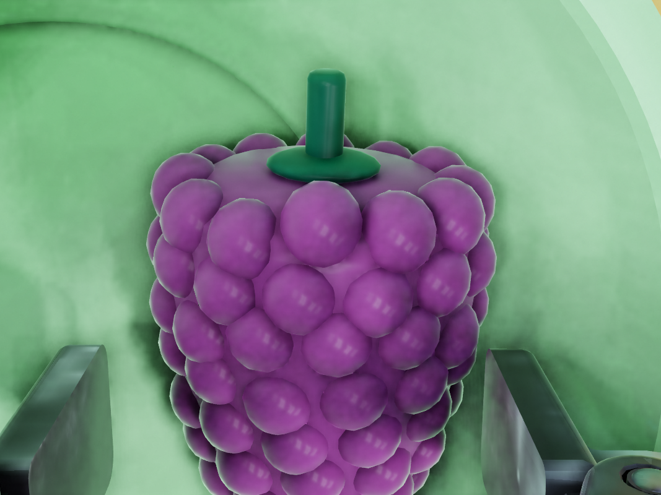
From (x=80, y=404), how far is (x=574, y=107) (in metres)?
0.074

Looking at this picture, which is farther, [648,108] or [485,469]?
[485,469]

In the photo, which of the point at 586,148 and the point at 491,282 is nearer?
the point at 586,148

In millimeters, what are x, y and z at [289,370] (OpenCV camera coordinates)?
(-5, 16, 118)

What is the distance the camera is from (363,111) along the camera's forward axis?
140 millimetres

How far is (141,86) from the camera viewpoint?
134 millimetres

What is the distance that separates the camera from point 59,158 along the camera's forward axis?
13.1cm

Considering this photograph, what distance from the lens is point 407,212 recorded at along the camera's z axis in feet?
0.362

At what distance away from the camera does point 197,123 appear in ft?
0.455

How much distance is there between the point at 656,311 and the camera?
0.122 metres

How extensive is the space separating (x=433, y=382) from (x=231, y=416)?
0.092 feet

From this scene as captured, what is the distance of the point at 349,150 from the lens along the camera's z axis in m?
0.125

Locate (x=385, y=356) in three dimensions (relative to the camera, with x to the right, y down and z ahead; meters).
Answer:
(0.007, 0.014, 0.117)

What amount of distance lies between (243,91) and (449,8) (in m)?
0.039

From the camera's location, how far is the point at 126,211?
0.137 meters

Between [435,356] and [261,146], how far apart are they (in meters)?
0.040
